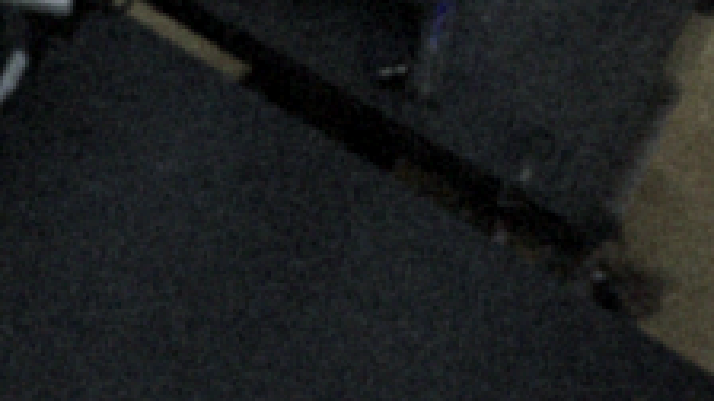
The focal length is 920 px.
Question: How big is the depth gap between the spot at pixel (562, 167) and the spot at pixel (208, 316)? Use inches. A rough figure will do. Leave out the unit.
Answer: 7

Question: How big is the depth gap between the spot at pixel (135, 116) and the spot at pixel (20, 361)? Use inches. A rough figure will do. Leave out the unit.
Answer: 6

Question: How big is the depth gap between the spot at pixel (352, 157) and the spot at pixel (33, 399)? Use inches. A rough figure will do. Leave out the unit.
Answer: 8

Question: From the camera, how far is the spot at pixel (14, 90)? Use inches. A rough figure will do. Leave out the unit.
Answer: 30

